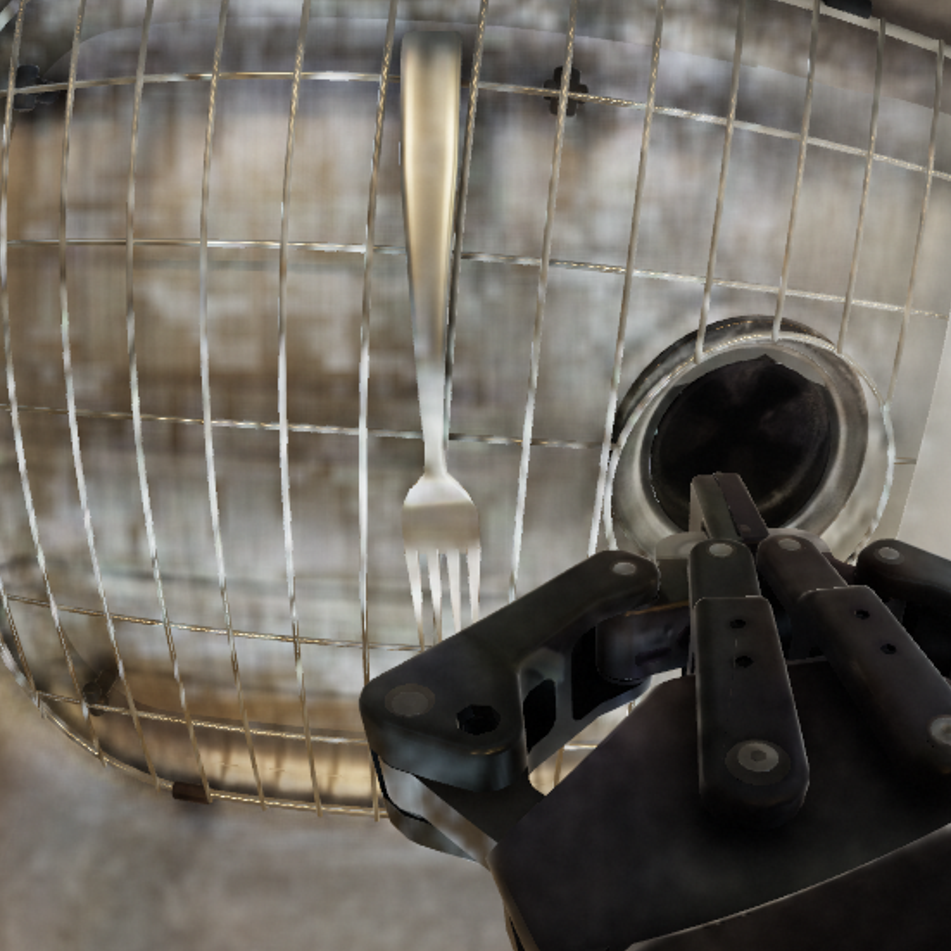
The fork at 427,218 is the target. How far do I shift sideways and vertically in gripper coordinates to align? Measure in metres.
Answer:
0.077 m left, 0.070 m up
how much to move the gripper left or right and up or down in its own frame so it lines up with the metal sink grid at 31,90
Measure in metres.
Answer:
0.216 m left, 0.127 m up
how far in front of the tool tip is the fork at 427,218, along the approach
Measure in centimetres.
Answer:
3.8 cm
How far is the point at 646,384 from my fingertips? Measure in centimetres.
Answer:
9.4 cm
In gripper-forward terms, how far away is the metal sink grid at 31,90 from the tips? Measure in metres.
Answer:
0.027 m
